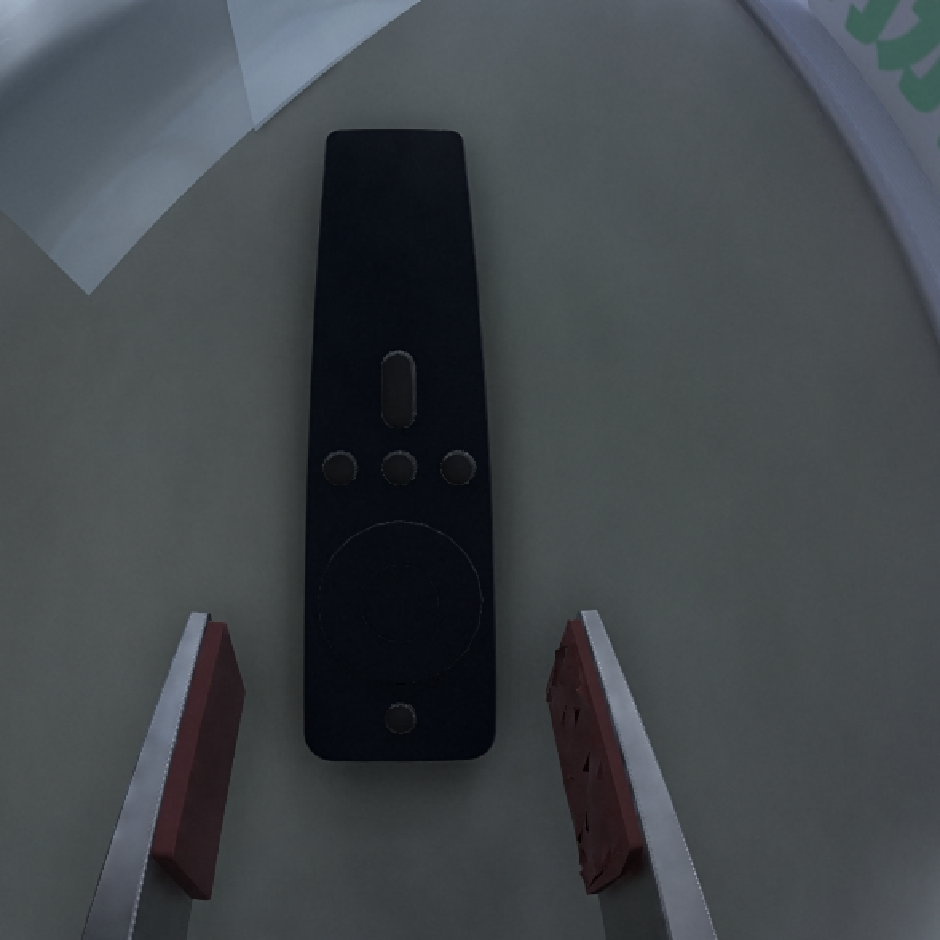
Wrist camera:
Query: Can you tell how far the black remote control at x=430, y=666 is from the camera?
A) 6.6 centimeters
B) 10.6 centimeters
C) 4.1 centimeters
Result: B
Query: The black remote control at x=430, y=666 width?
A) 1.8 centimeters
B) 0.9 centimeters
C) 3.6 centimeters
D) 0.5 centimeters
Result: C
Query: Checking: how far is the translucent plastic sheet at x=110, y=37 from the black remote control at x=430, y=666?
A) 28.4 centimeters
B) 45.6 centimeters
C) 17.7 centimeters
D) 73.1 centimeters
Result: C
Query: What's the depth of the translucent plastic sheet in this frame?
A) 6.9 centimeters
B) 23.2 centimeters
C) 12.6 centimeters
D) 42.7 centimeters
Result: C
